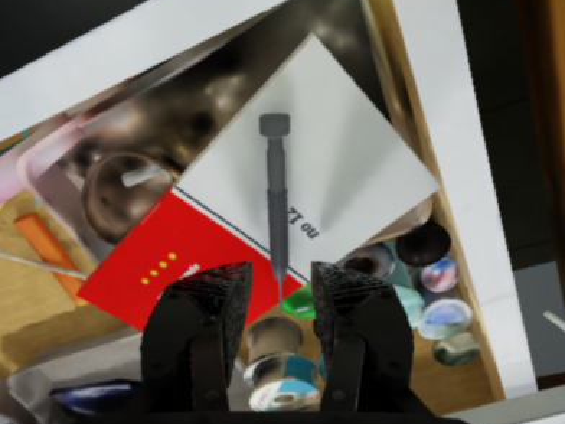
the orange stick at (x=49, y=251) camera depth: 27.3cm
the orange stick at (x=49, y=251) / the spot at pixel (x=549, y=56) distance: 30.1cm
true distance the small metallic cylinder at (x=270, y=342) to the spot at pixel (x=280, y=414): 23.2cm
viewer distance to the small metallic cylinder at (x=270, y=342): 30.1cm
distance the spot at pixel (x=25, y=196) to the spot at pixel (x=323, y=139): 19.5cm
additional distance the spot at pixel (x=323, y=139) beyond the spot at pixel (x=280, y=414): 10.7cm
